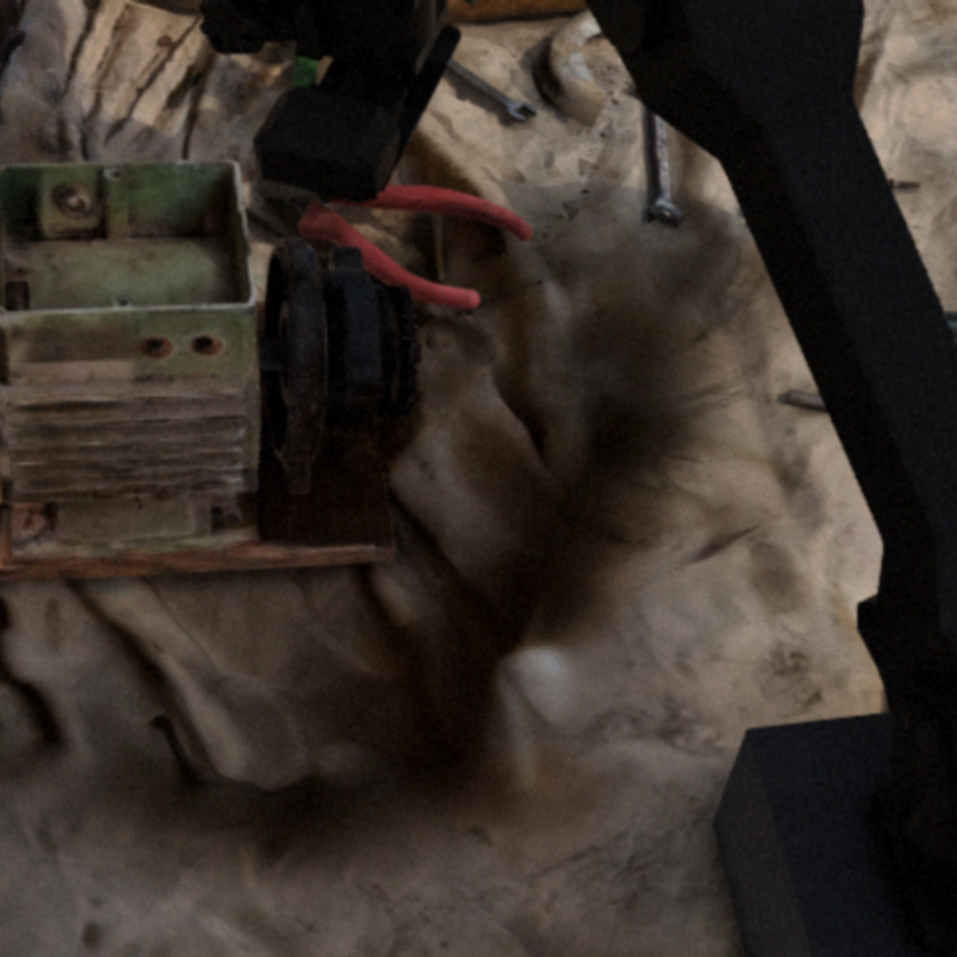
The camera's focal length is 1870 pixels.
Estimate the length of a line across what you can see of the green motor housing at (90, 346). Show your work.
Actual size ≈ 18.9 cm
Endpoints: (80, 161), (103, 577)
Size in pixels = √((103 − 80)² + (577 − 161)²) = 417 px
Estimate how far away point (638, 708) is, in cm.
83.8
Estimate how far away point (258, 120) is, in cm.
107.3
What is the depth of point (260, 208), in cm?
103.7
